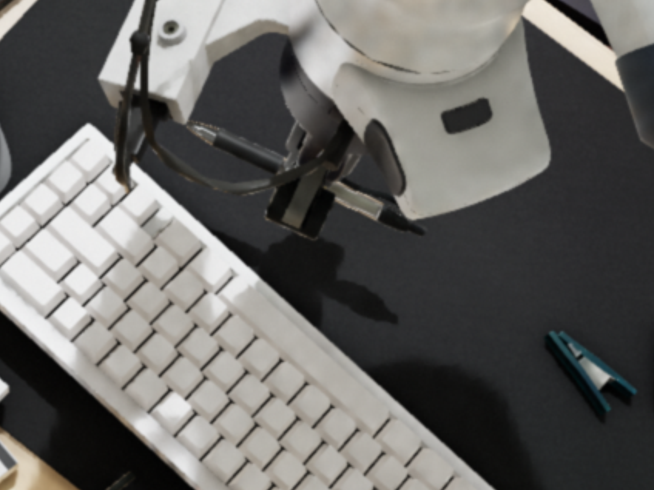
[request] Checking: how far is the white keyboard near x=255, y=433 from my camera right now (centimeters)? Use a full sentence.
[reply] Along the camera's viewing axis, the white keyboard near x=255, y=433 is 75.4 cm out.
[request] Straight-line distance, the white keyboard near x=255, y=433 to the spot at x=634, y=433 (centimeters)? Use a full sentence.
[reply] As the crow flies, the white keyboard near x=255, y=433 to the spot at x=634, y=433 is 23.2 cm.
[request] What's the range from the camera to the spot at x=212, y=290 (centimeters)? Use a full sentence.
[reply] The camera is separated from the spot at x=212, y=290 by 78.4 cm.
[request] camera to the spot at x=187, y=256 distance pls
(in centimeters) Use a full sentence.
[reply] The image puts the spot at x=187, y=256 at a depth of 78.6 cm.
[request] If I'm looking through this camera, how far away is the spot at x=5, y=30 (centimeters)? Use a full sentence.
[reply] The camera is separated from the spot at x=5, y=30 by 83.7 cm.
